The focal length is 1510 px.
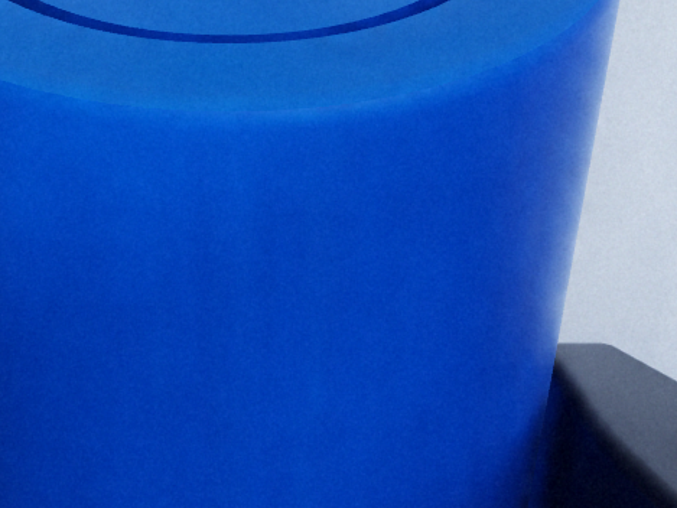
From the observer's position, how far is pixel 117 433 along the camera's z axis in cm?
6.0

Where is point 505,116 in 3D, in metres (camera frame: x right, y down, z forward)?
(0.006, -0.005, 0.055)

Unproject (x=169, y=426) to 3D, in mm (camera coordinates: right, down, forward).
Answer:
(-7, 7, 59)

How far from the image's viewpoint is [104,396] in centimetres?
5.9

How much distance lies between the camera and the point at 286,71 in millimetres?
53

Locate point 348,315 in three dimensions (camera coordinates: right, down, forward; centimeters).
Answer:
(0.0, 0.2, 5.7)

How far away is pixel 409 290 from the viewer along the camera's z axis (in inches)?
2.26

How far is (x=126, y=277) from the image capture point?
0.055 m

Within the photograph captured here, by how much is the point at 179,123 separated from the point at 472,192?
0.012m

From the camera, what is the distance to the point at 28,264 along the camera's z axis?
0.184 ft

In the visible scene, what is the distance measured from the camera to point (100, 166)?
5.2 centimetres

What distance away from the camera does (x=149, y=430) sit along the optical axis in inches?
2.34

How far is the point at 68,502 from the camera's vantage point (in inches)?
2.49
